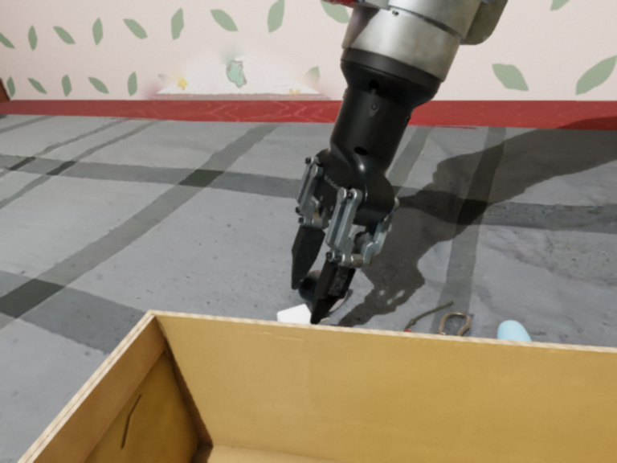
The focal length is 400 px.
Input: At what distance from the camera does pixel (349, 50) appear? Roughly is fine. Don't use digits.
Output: Twenty-six centimetres
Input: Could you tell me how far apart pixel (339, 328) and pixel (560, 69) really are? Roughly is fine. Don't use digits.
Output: Ninety centimetres
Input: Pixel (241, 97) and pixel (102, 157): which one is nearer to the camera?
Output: Pixel (102, 157)
